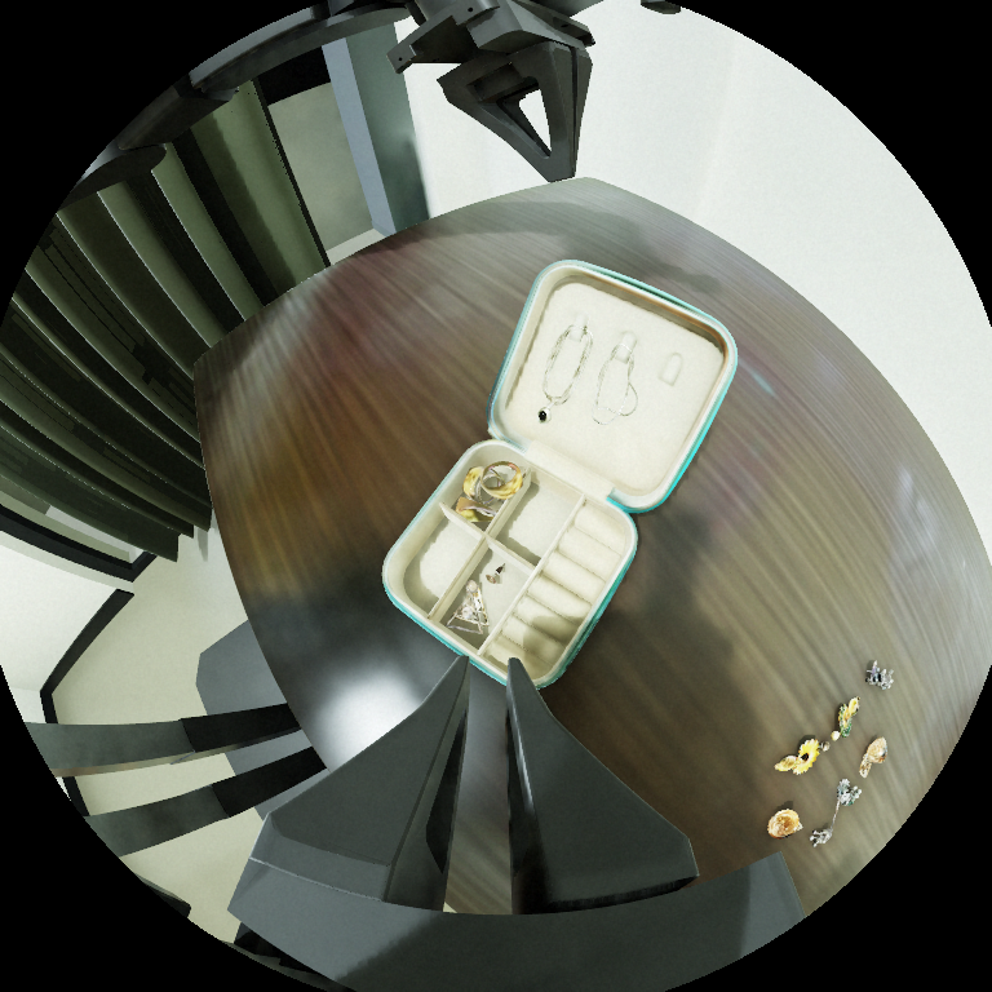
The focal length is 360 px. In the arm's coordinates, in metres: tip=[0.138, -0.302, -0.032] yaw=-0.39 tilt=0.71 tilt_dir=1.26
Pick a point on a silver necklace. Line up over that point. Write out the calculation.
Silver necklace: at (545, 417)
Where the gripper would land: (498, 659)
Gap right in the picture ≈ 0.021 m
Gap up in the picture ≈ 0.118 m
Picture right, in the arm's axes = (cos(yaw), sin(yaw)) = (cos(-0.39), sin(-0.39)) = (0.925, -0.380)
Picture up, in the arm's axes = (-sin(yaw), cos(yaw)) = (0.380, 0.925)
Move = gap right * picture right + gap up * picture up = 0.021 * (0.925, -0.380) + 0.118 * (0.380, 0.925) = (0.064, 0.101) m
New position = tip + move = (0.138, -0.302) + (0.064, 0.101) = (0.202, -0.201) m
Distance to move = sqrt(0.064^2 + 0.101^2) = 0.120 m
Lined up already (within 0.02 m)? 0.120 >= 0.02, so no
